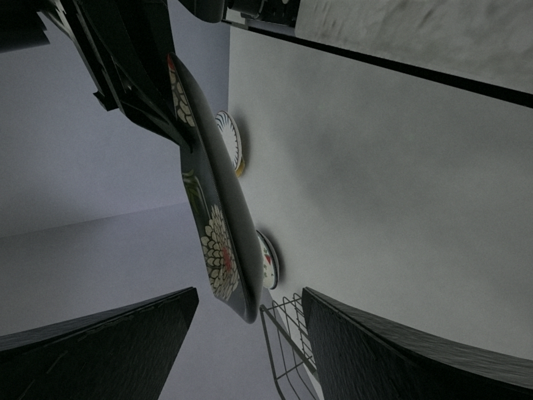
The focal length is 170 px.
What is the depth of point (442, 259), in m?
0.18
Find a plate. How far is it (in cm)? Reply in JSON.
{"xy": [274, 254], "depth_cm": 49.3}
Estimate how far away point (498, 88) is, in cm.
17.3
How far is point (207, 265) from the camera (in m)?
0.24
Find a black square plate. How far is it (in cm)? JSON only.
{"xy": [207, 203], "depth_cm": 24.2}
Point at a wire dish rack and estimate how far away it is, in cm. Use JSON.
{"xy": [312, 370], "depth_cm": 25.1}
